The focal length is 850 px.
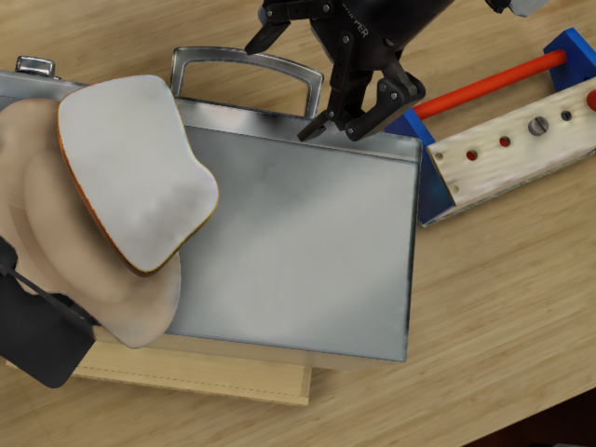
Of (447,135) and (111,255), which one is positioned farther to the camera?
(447,135)

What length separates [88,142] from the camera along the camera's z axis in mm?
658

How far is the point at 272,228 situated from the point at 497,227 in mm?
399

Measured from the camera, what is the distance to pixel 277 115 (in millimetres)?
742

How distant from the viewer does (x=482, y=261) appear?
1.01 meters

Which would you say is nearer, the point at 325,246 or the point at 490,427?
the point at 325,246

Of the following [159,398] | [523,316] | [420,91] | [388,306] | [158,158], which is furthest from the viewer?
[523,316]

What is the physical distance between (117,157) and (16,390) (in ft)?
1.16

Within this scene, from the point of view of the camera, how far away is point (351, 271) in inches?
28.40

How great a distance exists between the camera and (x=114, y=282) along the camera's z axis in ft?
2.21

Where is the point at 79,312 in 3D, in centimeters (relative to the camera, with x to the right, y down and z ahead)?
(-17.2, 7.0, 67.3)

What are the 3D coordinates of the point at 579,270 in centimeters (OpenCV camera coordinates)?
(33.8, 5.6, 102.5)

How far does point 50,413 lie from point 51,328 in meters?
0.26

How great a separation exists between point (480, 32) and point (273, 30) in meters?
0.52

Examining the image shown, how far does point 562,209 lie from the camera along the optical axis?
40.89 inches

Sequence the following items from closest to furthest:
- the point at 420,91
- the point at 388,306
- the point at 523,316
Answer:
the point at 420,91 < the point at 388,306 < the point at 523,316

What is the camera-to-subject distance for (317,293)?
712 mm

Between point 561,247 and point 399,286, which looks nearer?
point 399,286

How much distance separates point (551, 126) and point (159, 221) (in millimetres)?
480

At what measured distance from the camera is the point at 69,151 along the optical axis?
25.67 inches

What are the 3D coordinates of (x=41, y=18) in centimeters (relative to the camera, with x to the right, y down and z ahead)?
(-29.3, -23.4, 97.5)

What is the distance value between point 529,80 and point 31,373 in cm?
70.8

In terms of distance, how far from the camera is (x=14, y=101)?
2.289ft
